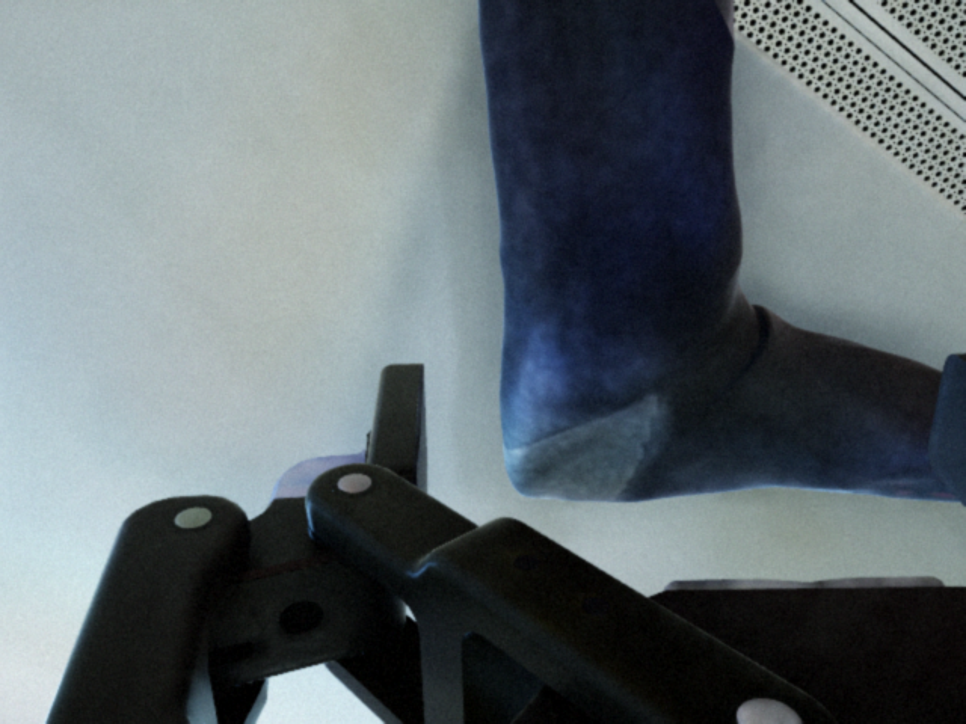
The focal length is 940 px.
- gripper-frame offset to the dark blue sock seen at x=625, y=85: 0.1 cm to the left, 4.4 cm up and 6.0 cm forward
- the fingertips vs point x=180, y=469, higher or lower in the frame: Higher
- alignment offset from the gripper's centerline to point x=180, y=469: 13.5 cm to the left and 9.0 cm down
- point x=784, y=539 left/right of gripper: Right
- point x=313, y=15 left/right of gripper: Left
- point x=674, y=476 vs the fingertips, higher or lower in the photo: Lower
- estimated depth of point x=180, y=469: 31.8 cm
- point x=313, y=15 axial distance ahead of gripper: 10.3 cm
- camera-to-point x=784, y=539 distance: 32.5 cm
